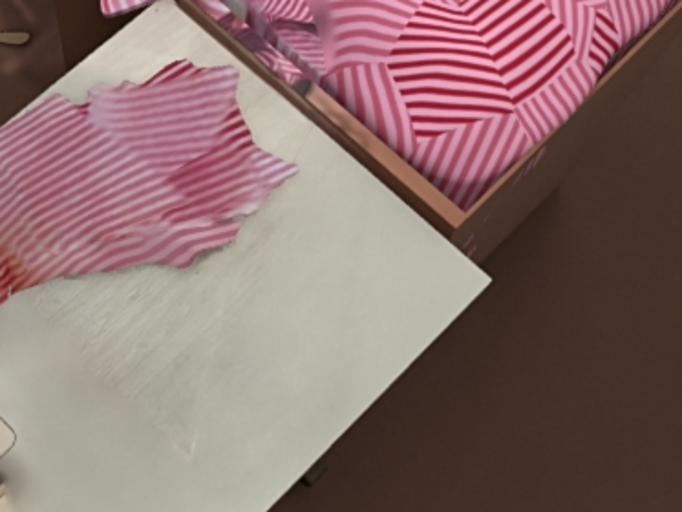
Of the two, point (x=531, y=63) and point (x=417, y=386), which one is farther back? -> point (x=417, y=386)
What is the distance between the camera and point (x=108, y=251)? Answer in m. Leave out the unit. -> 1.18
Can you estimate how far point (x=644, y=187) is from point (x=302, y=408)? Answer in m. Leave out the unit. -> 1.28
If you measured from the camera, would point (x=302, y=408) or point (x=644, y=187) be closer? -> point (x=302, y=408)
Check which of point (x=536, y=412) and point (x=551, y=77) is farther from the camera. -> point (x=536, y=412)
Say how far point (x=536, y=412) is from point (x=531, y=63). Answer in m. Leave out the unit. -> 0.86
